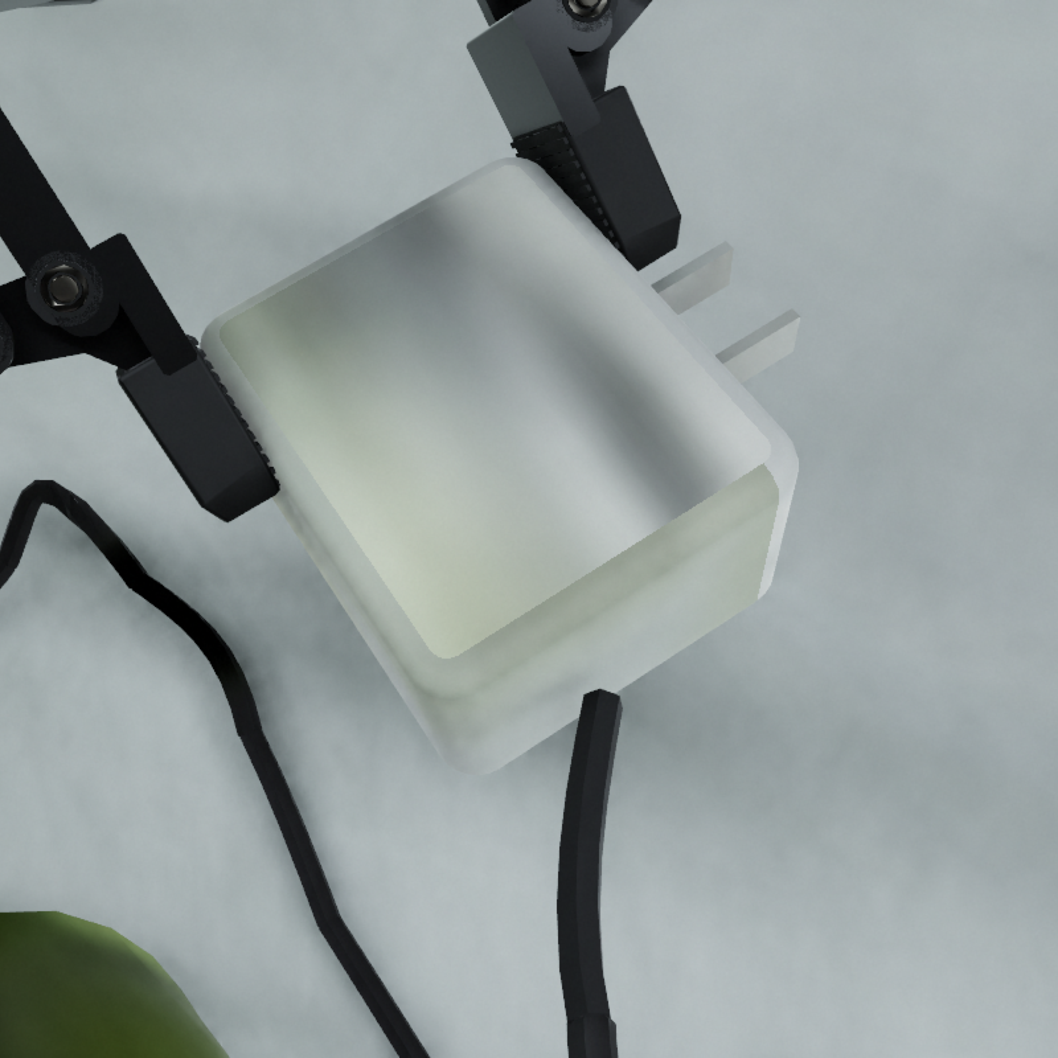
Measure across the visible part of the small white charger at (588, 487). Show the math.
Physical span ≈ 5.8 cm
Edges: (407, 209), (690, 644)
Span in the image = √((690 - 407)² + (644 - 209)²) = 519 px
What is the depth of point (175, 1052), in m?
0.14
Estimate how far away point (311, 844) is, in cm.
22.3
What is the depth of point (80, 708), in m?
0.24
